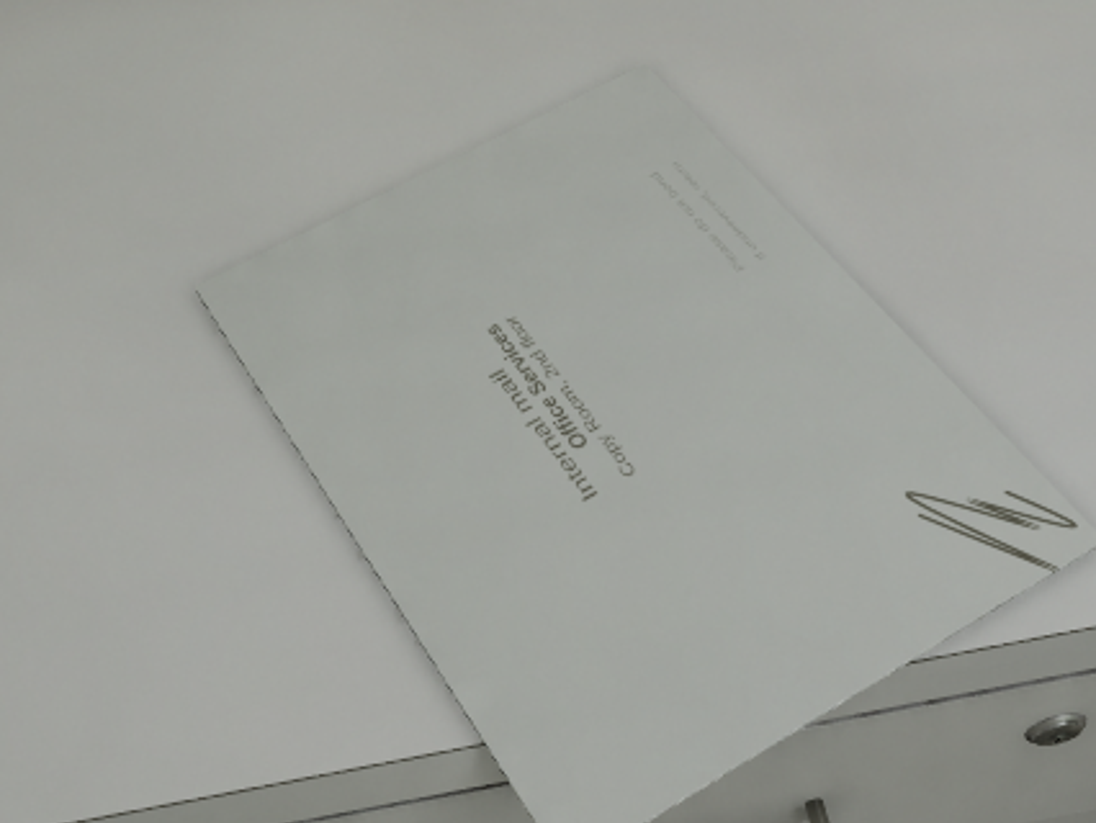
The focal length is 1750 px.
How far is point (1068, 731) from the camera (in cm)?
70.1
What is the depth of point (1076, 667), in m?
0.656
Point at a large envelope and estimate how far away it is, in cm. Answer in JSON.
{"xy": [734, 554], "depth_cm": 65.8}
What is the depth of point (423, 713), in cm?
63.5
